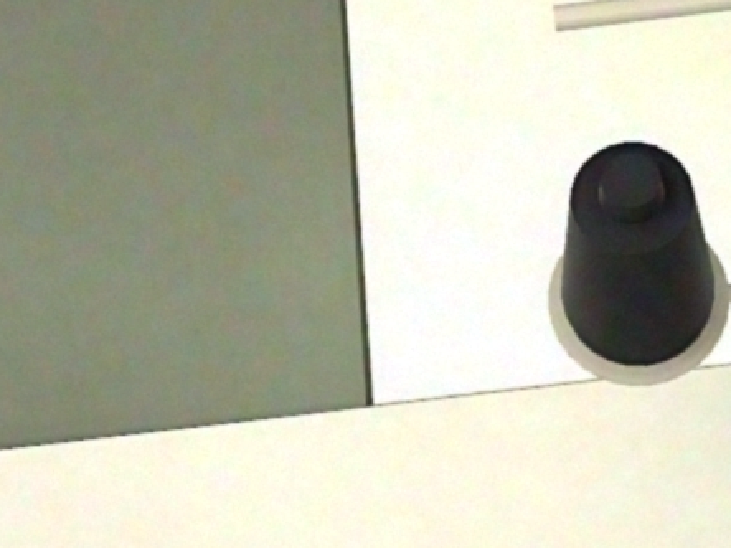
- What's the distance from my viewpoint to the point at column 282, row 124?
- 1175 millimeters
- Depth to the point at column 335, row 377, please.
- 1107 millimeters
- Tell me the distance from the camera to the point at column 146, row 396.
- 1121 millimeters
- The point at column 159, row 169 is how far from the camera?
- 1177 millimeters
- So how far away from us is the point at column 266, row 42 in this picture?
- 1199 millimeters
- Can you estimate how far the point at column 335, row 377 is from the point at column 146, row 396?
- 112 millimeters
